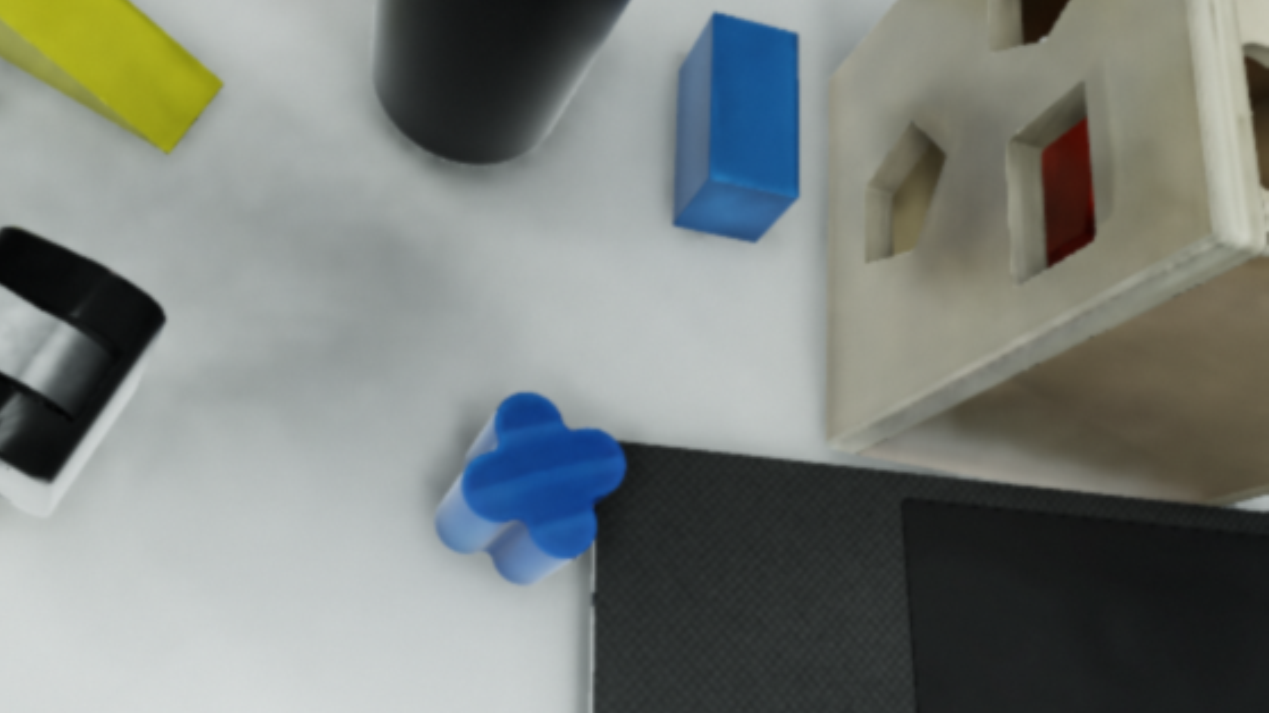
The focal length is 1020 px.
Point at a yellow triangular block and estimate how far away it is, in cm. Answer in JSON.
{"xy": [80, 28], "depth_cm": 27.8}
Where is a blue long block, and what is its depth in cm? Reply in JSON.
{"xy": [738, 151], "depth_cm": 30.6}
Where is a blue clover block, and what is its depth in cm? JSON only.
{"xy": [534, 493], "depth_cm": 24.8}
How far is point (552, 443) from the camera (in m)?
0.25
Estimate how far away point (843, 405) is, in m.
0.32
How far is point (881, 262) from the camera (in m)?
0.31
